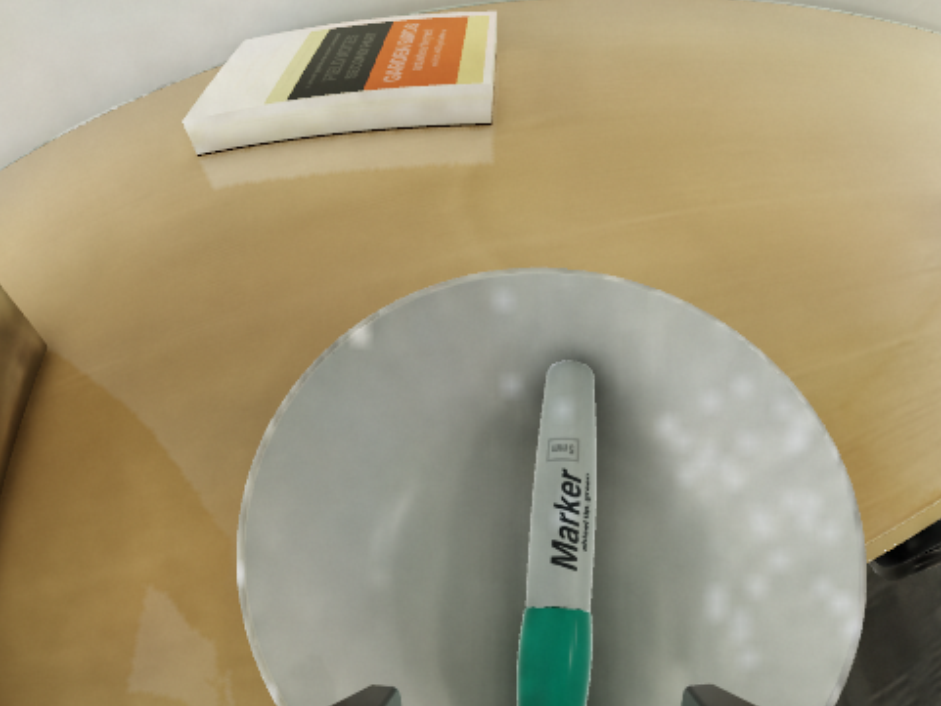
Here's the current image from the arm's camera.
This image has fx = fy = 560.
- Camera distance of the marker at pixel [572, 444]?
(1) 177 mm
(2) 123 mm
(3) 86 mm
(4) 254 mm
- (1)
- Does the marker at pixel [572, 444] measure wider than 40 mm across?
(1) Yes
(2) No
- (2)
- If I drew a straight line from the marker at pixel [572, 444] to the book at pixel [388, 53], how long would it be?
(1) 162 mm
(2) 314 mm
(3) 84 mm
(4) 43 mm
- (2)
